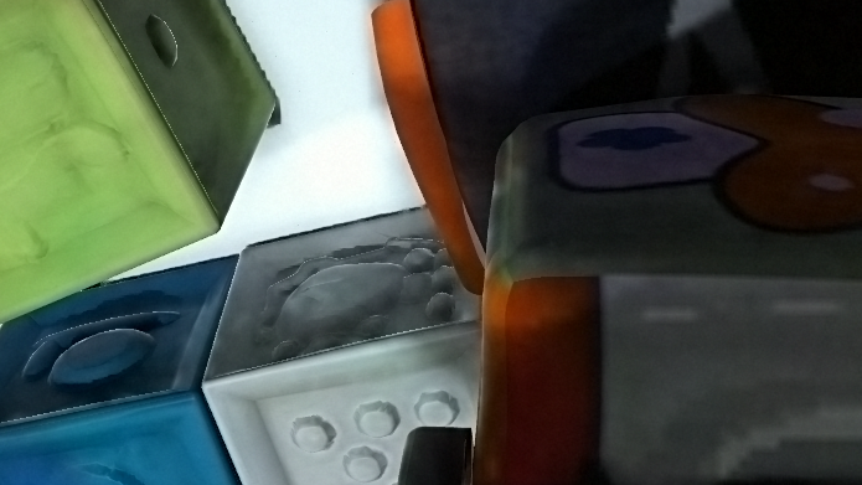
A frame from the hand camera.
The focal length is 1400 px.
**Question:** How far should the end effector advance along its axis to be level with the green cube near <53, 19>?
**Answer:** 7.1 cm in the pointing direction.

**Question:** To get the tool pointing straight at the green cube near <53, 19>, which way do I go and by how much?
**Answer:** 10.8 cm to the left and 4.2 cm up to line up with the green cube near <53, 19>.

